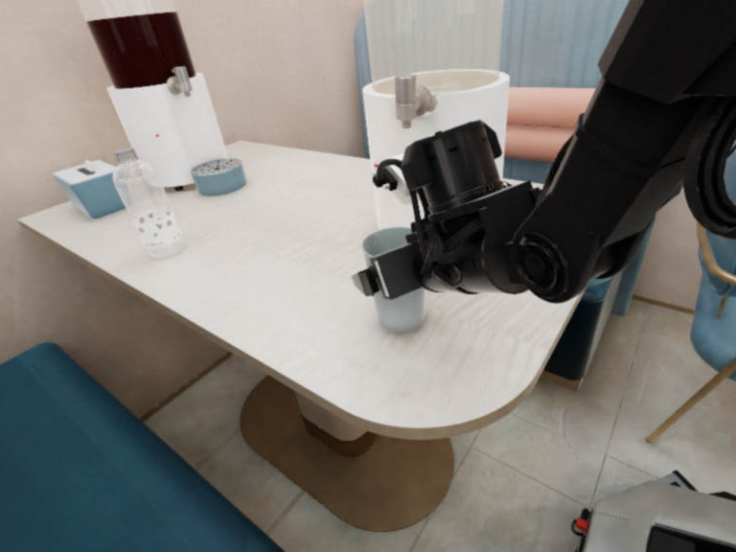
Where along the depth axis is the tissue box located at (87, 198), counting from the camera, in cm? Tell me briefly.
89.9 centimeters from the camera.

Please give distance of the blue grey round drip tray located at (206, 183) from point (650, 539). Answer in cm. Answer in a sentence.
My estimate is 112.3 centimeters.

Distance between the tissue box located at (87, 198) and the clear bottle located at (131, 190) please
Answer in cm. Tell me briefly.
Somewhere around 32.7 centimeters.

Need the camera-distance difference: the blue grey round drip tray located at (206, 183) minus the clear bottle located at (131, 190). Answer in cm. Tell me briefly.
Roughly 28.8 centimeters farther from the camera.

